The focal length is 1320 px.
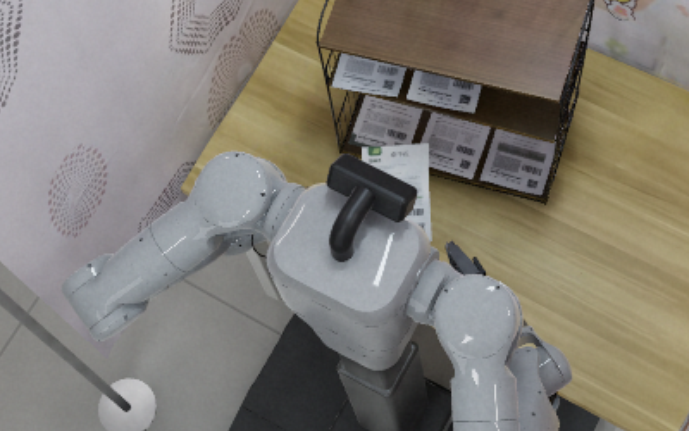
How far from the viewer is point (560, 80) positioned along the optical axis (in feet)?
6.633

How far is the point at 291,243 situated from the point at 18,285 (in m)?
1.564

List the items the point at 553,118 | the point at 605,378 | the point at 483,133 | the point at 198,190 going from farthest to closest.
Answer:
1. the point at 483,133
2. the point at 605,378
3. the point at 553,118
4. the point at 198,190

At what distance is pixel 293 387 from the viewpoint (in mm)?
3033

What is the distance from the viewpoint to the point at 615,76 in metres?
2.485

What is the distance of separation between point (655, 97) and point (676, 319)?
0.423m

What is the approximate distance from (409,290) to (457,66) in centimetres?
38.8

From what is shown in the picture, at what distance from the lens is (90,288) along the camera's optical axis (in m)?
2.018

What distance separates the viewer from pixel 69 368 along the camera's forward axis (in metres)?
3.163

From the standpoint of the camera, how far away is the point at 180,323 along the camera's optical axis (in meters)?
3.176

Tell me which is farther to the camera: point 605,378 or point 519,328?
point 605,378

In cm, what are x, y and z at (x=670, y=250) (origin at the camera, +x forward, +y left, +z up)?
(235.9, -57.3, -6.2)

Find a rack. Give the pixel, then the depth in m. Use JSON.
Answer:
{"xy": [374, 14], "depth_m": 2.091}

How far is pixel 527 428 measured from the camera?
1.981 metres

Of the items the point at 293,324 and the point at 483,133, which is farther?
the point at 293,324

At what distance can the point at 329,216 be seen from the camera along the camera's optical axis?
1883 mm

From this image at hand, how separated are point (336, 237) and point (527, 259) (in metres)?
0.668

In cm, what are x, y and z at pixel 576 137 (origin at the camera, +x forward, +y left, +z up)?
(245.0, -42.5, 14.4)
